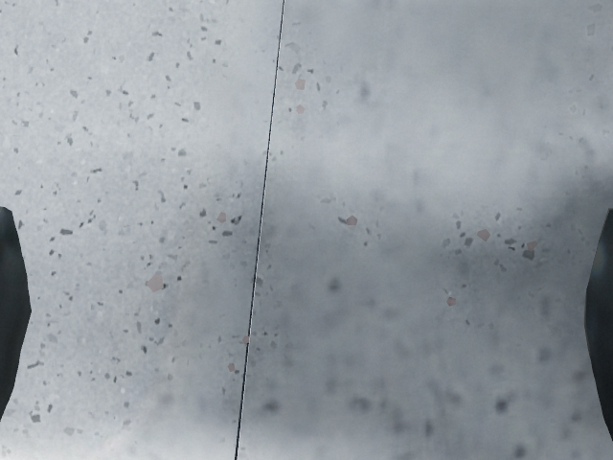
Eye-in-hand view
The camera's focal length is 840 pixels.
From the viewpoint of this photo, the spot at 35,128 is 18.6 cm away.
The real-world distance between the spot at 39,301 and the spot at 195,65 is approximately 6.2 cm.
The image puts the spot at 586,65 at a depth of 18.4 cm.
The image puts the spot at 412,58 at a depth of 18.5 cm.
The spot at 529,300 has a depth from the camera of 18.1 cm.
